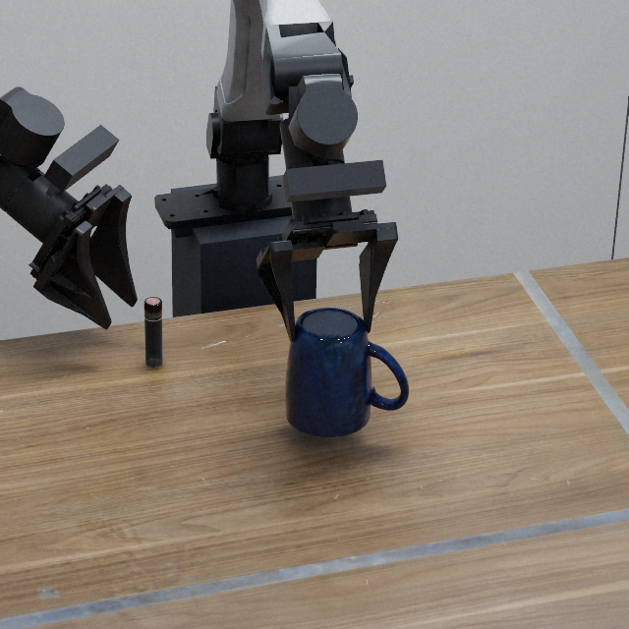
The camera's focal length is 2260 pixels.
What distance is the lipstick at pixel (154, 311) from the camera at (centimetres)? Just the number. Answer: 231
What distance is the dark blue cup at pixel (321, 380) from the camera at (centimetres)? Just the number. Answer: 216
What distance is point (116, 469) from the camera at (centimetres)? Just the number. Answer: 219
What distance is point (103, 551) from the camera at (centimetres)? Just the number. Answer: 208
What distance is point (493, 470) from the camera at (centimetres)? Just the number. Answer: 220
